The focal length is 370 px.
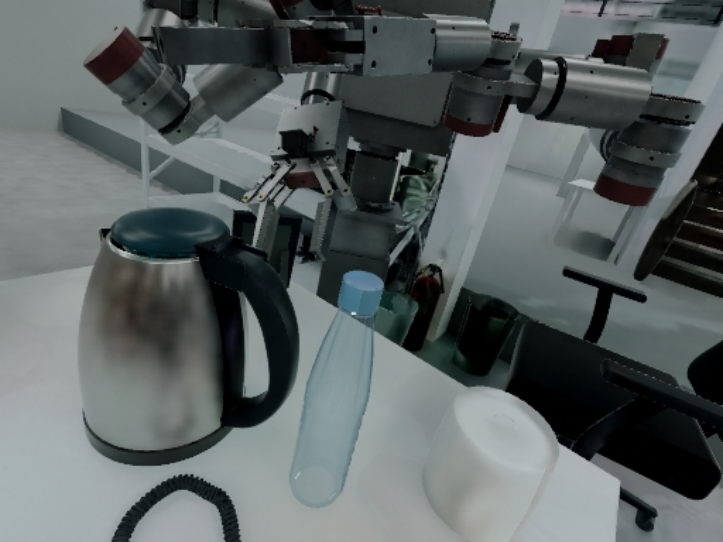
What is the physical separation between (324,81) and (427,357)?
1.666m

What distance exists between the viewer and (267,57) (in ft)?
0.857

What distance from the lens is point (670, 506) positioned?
1.393 meters

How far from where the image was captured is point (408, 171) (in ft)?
6.652

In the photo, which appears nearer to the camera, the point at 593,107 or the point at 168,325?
the point at 168,325

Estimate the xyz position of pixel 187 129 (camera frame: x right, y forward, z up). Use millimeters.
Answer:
(-252, 532, 205)

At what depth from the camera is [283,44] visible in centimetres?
24.6

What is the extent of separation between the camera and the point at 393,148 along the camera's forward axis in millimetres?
783

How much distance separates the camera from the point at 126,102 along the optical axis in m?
0.496

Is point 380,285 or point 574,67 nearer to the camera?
point 380,285

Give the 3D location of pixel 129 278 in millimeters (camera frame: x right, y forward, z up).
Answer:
(-182, 288, -6)

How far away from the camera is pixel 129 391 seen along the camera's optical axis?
30.7cm

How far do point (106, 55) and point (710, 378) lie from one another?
1.594m

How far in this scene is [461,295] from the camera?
2116 mm

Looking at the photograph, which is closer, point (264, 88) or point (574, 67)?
point (574, 67)

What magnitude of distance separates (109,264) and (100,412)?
135 millimetres

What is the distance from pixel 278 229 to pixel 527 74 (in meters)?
0.427
